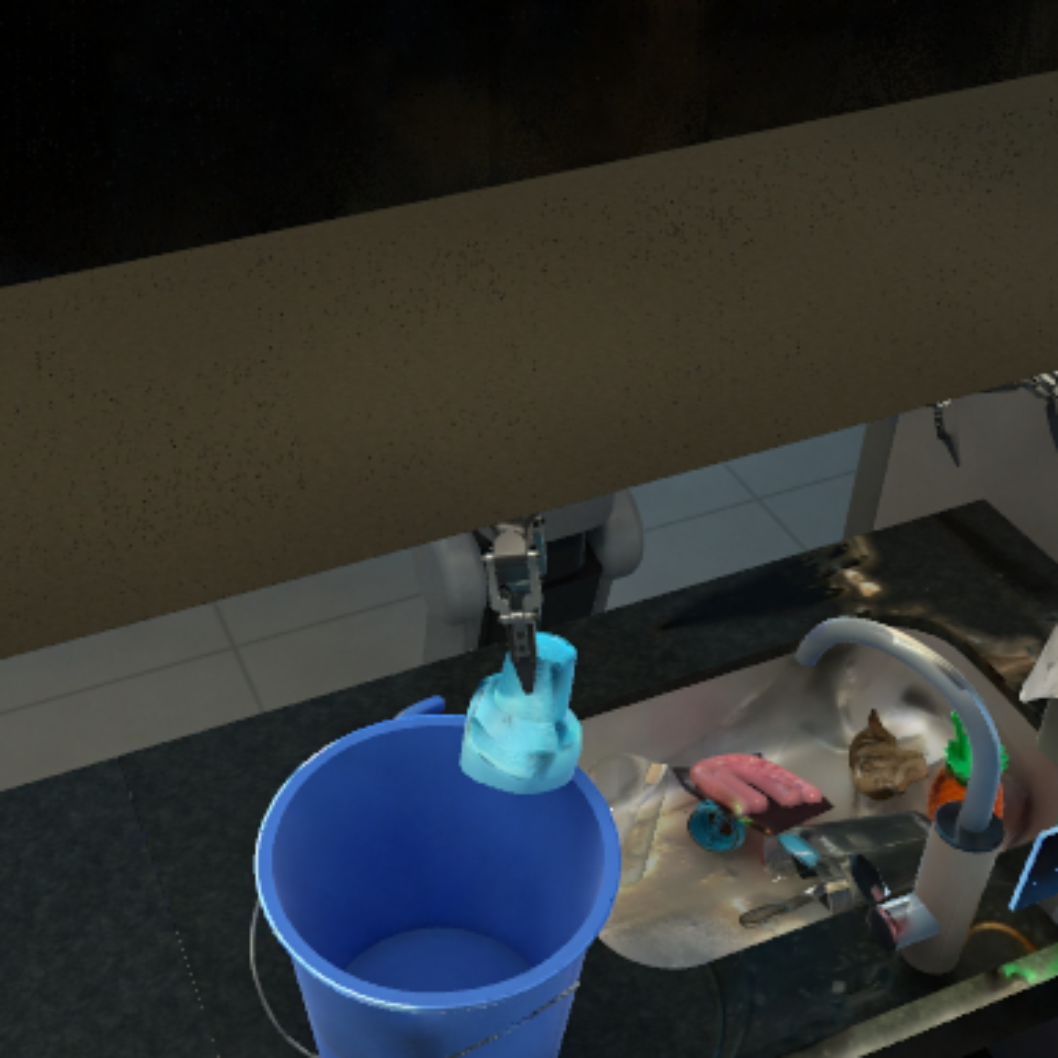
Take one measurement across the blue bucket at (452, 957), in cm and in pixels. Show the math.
Real span ≈ 26.2 cm
Opposite edges: (255, 853), (579, 971)
Apparent span = √((579 − 255)² + (971 − 853)²) = 345 px
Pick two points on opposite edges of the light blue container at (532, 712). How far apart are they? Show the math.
Real span ≈ 8.4 cm
Opposite edges: (469, 704), (576, 719)
Apparent span = √((576 − 469)² + (719 − 704)²) = 108 px
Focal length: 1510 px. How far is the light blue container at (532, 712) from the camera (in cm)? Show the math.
Depth = focal length × real span / apparent span = 1510 × 8.4 / 108 = 117.4 cm
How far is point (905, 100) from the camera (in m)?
1.070
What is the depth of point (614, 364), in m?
0.819
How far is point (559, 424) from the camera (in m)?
0.777
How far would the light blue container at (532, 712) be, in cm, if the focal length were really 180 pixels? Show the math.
Depth = focal length × real span / apparent span = 180 × 8.4 / 108 = 14.0 cm
